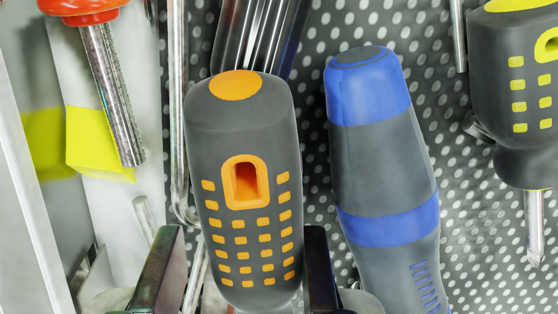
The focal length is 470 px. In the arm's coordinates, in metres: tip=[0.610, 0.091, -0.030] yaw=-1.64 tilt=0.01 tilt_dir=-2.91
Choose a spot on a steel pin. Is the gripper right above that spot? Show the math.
Steel pin: at (457, 40)
Going straight down, the gripper lands at: (245, 223)
Offset right in the image ≈ 0.068 m
Offset up in the image ≈ 0.060 m
Image right, in the arm's axes = (cos(yaw), sin(yaw)) = (cos(-1.64), sin(-1.64)) = (-0.069, -0.998)
Image up, in the arm's axes = (-sin(yaw), cos(yaw)) = (0.998, -0.069)
Move = offset right * image right + offset up * image up = 0.068 * (-0.069, -0.998) + 0.060 * (0.998, -0.069) = (0.055, -0.072) m
Target = tip + move = (0.610, 0.091) + (0.055, -0.072) = (0.665, 0.019) m
Distance to move = sqrt(0.055^2 + (-0.072)^2) = 0.091 m
Lined up (within 0.02 m)? 0.091 >= 0.02, so no
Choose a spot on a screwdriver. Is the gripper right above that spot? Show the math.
Screwdriver: at (150, 16)
Going straight down, the gripper lands at: (245, 223)
Offset right in the image ≈ -0.030 m
Offset up in the image ≈ 0.067 m
Image right, in the arm's axes = (cos(yaw), sin(yaw)) = (cos(-1.64), sin(-1.64)) = (-0.069, -0.998)
Image up, in the arm's axes = (-sin(yaw), cos(yaw)) = (0.998, -0.069)
Move = offset right * image right + offset up * image up = -0.030 * (-0.069, -0.998) + 0.067 * (0.998, -0.069) = (0.069, 0.025) m
Target = tip + move = (0.610, 0.091) + (0.069, 0.025) = (0.679, 0.116) m
Distance to move = sqrt(0.069^2 + 0.025^2) = 0.073 m
Lined up (within 0.02 m)? 0.073 >= 0.02, so no
